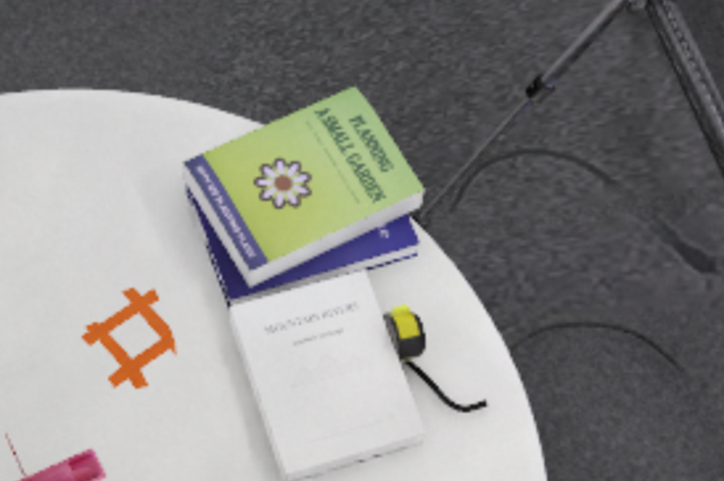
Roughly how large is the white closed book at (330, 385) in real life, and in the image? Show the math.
Physical size ≈ 23.8 cm
Edges: (298, 288), (356, 463)
Apparent size = √((356 - 298)² + (463 - 288)²) = 184 px
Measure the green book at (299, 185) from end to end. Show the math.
Physical size ≈ 26.1 cm
Edges: (211, 227), (393, 141)
Apparent size = √((393 - 211)² + (227 - 141)²) = 201 px
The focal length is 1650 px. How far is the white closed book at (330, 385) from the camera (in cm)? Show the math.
Distance from the camera = focal length · physical size / apparent size = 1650 · 23.8 / 184 = 213.4 cm
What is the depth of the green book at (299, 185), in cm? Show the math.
Distance from the camera = focal length · physical size / apparent size = 1650 · 26.1 / 201 = 214.3 cm
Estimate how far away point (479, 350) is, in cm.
210.8
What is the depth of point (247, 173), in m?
2.093
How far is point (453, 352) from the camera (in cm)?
210.4
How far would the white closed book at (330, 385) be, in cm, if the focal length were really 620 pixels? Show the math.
Distance from the camera = focal length · physical size / apparent size = 620 · 23.8 / 184 = 80.2 cm
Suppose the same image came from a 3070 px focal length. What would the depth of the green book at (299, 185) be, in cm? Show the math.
Distance from the camera = focal length · physical size / apparent size = 3070 · 26.1 / 201 = 398.6 cm
